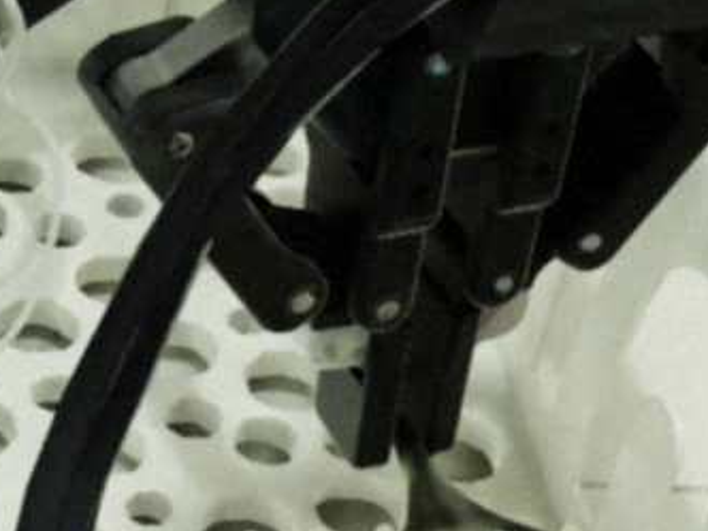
> Estimate the true distance between the spot at pixel (419, 331) and the spot at pixel (674, 508). Give it in cm.
16
> Is it the spot at pixel (674, 508) or the spot at pixel (282, 286) that's closer to the camera?
spot at pixel (282, 286)
> How far from the spot at pixel (483, 94) is the spot at pixel (314, 369) in cm?
20
> What depth does the camera see the spot at pixel (689, 459) at in cm?
65
